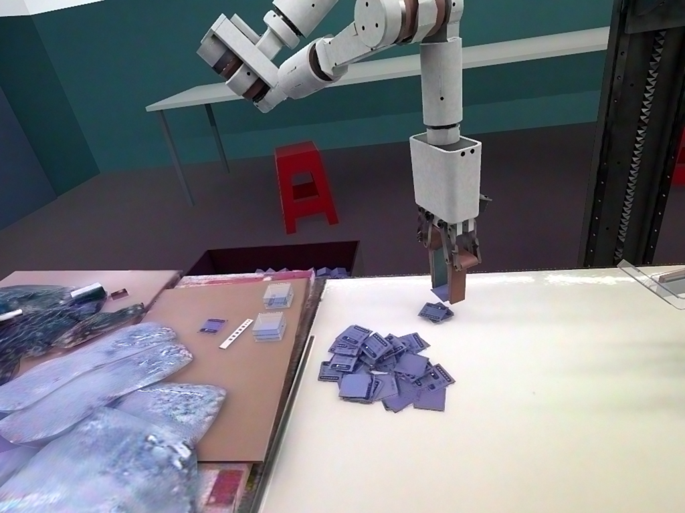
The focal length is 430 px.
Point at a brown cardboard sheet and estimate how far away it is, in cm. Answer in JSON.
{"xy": [240, 407], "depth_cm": 47.2}
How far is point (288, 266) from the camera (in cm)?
143.1
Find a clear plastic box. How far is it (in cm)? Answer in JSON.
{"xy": [262, 324], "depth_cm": 56.2}
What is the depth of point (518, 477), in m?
0.380
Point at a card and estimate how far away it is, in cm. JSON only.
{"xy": [356, 334], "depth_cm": 55.0}
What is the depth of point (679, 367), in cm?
45.6
